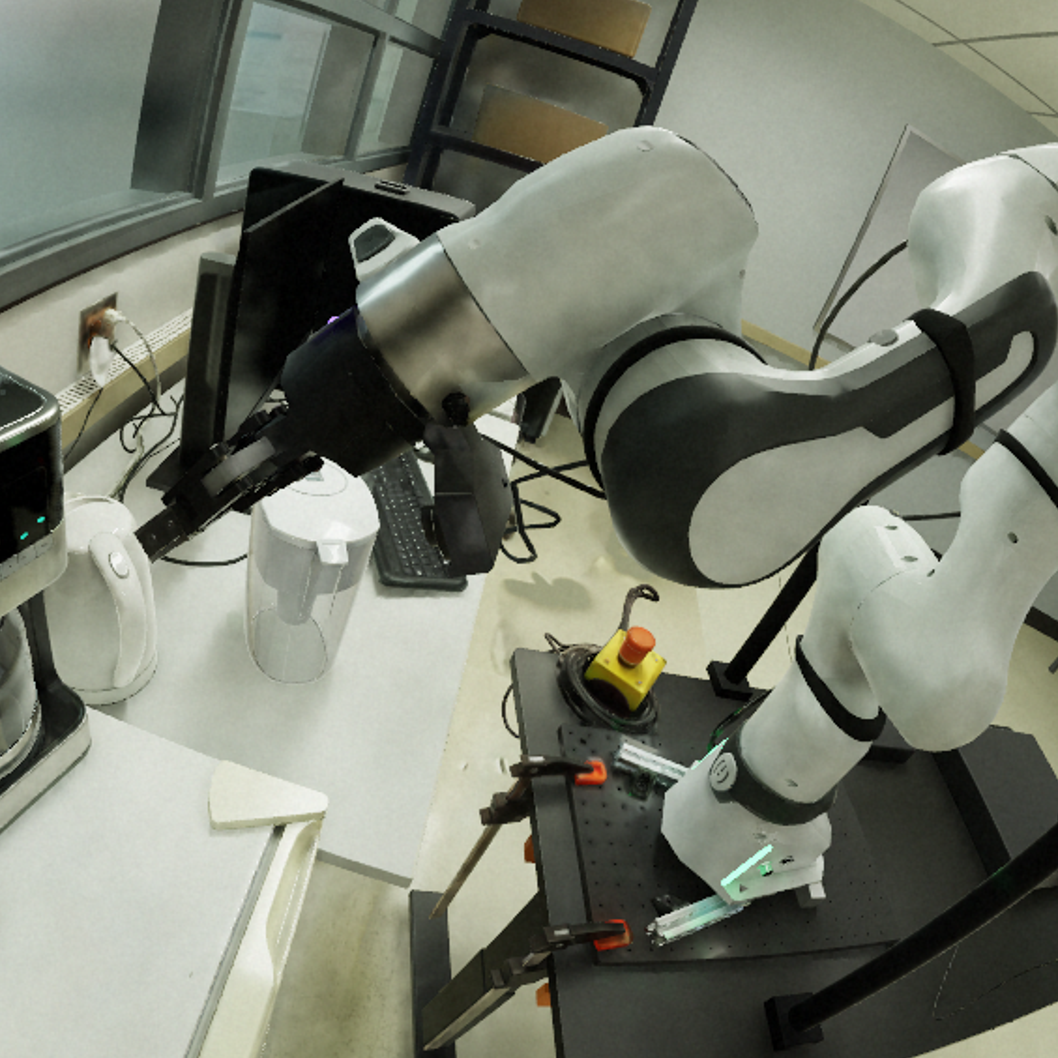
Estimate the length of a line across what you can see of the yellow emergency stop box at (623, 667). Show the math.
Physical size ≈ 8.0 cm
Endpoints: (600, 651), (651, 687)
Size in the image = sqrt((651 - 600)^2 + (687 - 651)^2) = 62 px
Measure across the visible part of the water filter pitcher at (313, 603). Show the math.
Physical size ≈ 13.9 cm
Endpoints: (245, 587), (351, 612)
Size in the image = sqrt((351 - 245)^2 + (612 - 587)^2) = 109 px
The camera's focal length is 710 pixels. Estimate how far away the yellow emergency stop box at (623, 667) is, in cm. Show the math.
Depth = focal length * physical size / size in the image = 710 * 8.0 / 62 = 91.6 cm
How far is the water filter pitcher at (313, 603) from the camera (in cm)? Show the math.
Depth = focal length * physical size / size in the image = 710 * 13.9 / 109 = 90.5 cm
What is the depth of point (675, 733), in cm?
90.2
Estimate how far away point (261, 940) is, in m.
0.536
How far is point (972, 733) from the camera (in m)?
0.415
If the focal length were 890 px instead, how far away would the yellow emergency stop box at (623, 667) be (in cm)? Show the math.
Depth = focal length * physical size / size in the image = 890 * 8.0 / 62 = 114.8 cm
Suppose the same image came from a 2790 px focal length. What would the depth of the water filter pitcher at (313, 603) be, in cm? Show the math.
Depth = focal length * physical size / size in the image = 2790 * 13.9 / 109 = 355.8 cm
